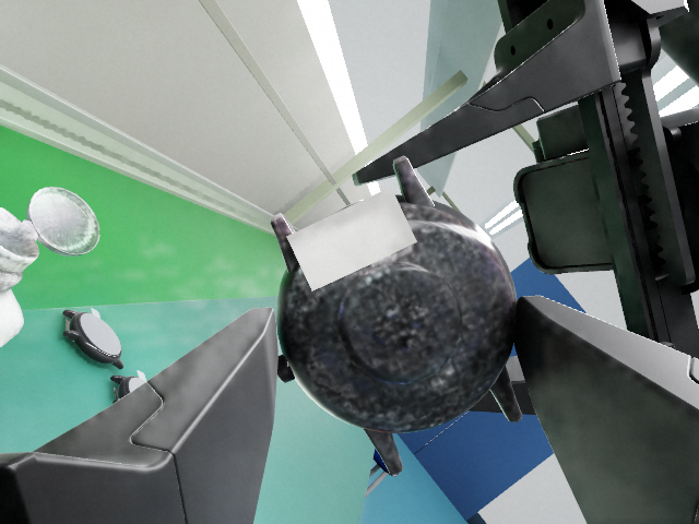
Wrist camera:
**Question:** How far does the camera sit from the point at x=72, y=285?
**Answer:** about 503 mm

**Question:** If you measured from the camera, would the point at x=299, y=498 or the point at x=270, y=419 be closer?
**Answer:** the point at x=270, y=419

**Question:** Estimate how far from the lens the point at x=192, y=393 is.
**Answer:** about 72 mm

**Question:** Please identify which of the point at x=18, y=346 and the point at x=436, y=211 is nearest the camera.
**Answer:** the point at x=436, y=211

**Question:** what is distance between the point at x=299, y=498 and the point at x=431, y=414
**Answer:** about 517 mm

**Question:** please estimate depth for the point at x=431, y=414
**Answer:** about 109 mm

